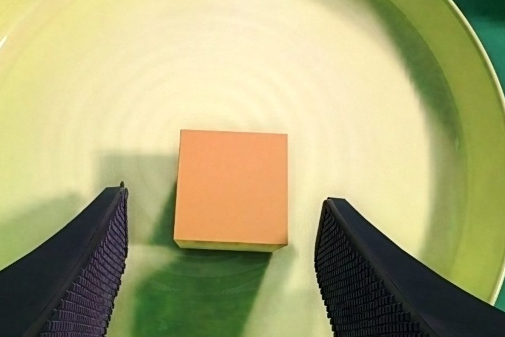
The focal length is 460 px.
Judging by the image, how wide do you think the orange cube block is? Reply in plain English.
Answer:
It measures about 30 mm.
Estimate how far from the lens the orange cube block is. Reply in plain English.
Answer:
Estimated at 120 mm.
